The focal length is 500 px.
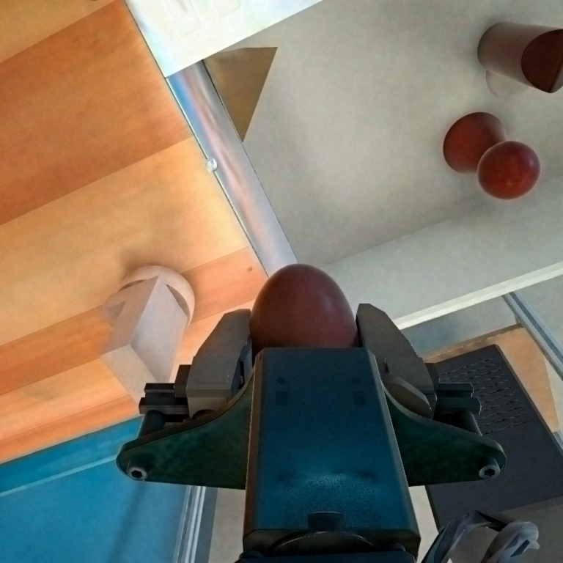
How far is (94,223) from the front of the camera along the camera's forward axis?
24.8 cm

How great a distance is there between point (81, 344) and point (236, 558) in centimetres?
122.2

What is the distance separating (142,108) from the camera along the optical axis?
22.1cm

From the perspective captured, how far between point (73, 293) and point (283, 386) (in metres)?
0.20

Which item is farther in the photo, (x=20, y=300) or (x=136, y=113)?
(x=20, y=300)

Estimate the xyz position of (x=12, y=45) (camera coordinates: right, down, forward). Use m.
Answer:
(-0.112, -0.098, 0.208)

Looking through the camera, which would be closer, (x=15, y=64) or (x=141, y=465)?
(x=141, y=465)

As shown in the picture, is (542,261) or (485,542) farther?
(485,542)

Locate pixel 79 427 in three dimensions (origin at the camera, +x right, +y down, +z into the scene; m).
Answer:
(-0.128, 0.092, 0.318)

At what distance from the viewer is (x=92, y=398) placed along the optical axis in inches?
12.03

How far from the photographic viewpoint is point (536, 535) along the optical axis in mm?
93

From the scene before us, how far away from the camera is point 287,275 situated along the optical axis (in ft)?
0.52

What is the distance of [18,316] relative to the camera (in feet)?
0.90

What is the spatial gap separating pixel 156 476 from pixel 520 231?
0.25 m

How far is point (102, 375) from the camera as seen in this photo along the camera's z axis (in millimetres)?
297

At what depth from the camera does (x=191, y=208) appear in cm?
24.4

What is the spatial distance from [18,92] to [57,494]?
1.927 feet
